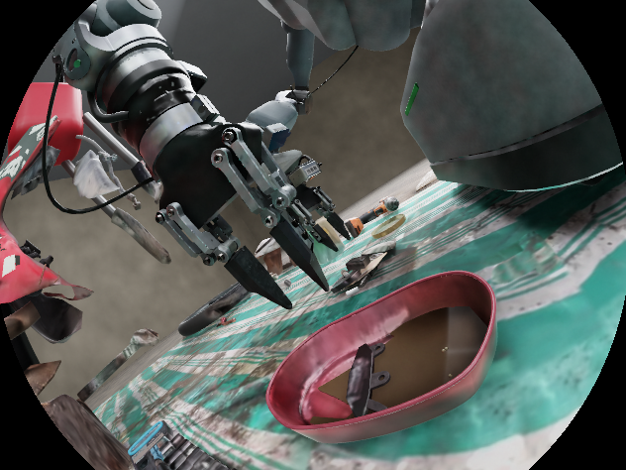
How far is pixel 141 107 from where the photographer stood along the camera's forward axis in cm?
8.7

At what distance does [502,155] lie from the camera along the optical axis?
14.3 centimetres

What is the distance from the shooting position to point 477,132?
16.6cm

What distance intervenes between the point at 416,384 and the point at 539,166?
0.199 m

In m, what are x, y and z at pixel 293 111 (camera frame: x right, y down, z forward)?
(-0.053, -0.341, 0.543)

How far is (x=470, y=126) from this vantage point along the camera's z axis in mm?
172

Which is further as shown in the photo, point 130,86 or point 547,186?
point 547,186

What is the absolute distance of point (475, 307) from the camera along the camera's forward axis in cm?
13.9

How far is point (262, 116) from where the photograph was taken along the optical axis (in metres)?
0.472

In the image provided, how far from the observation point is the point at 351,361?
0.190 meters

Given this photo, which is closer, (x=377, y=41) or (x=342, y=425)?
(x=342, y=425)

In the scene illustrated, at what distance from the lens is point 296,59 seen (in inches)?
21.35

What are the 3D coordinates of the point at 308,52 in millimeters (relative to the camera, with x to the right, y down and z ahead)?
(-13, -581, 531)

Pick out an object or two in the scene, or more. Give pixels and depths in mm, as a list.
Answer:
- orange impact wrench [393, 205]: 715 mm
- yellowish plastic lid [377, 231]: 640 mm
- wheel [224, 300]: 902 mm

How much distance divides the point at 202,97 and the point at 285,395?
244 mm

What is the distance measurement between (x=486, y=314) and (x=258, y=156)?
198 mm

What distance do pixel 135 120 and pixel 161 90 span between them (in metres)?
0.024

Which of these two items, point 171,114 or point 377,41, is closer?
point 171,114
